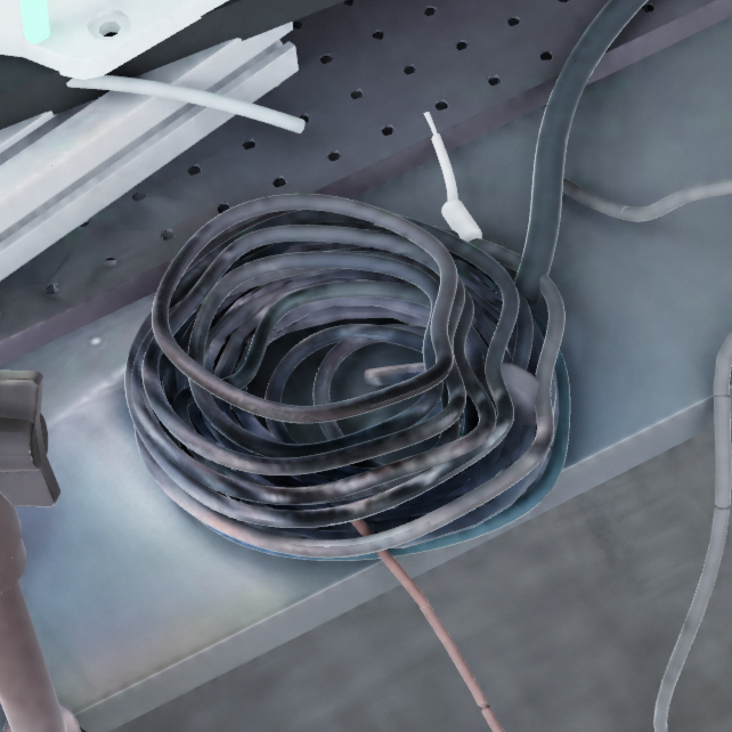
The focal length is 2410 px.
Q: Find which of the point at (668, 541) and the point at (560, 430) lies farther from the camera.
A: The point at (668, 541).
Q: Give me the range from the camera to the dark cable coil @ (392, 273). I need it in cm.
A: 90.8 cm.
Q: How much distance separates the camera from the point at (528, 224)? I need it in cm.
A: 96.1 cm.
